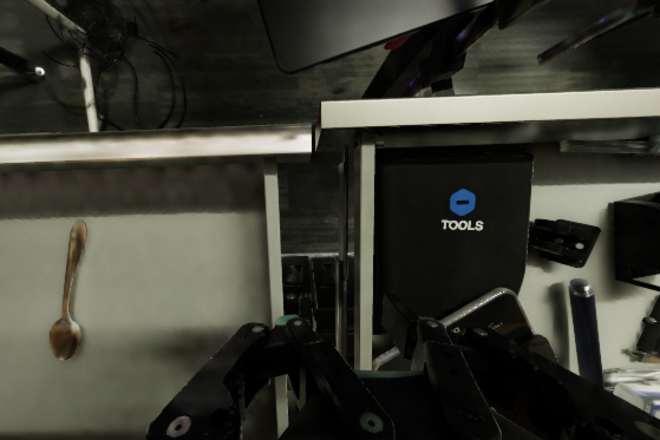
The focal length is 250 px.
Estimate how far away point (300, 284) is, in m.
0.585
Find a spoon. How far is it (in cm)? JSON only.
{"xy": [60, 340], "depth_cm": 27.5}
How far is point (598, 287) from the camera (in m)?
0.259
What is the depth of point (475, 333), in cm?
10.9
